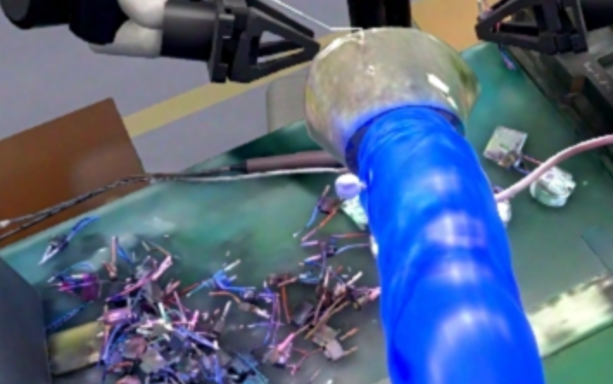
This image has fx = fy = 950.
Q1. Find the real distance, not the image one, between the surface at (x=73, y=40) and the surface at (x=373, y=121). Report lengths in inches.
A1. approximately 67.5 in

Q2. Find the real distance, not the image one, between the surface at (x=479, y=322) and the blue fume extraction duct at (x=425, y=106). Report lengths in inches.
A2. approximately 8.5 in

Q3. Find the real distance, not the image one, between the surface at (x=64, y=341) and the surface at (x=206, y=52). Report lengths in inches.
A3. approximately 12.2 in

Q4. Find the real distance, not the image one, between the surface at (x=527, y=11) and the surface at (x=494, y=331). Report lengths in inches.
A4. approximately 22.3 in

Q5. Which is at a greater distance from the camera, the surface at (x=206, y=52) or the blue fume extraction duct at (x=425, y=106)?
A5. the surface at (x=206, y=52)

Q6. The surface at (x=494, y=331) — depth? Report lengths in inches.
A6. approximately 23.5 in

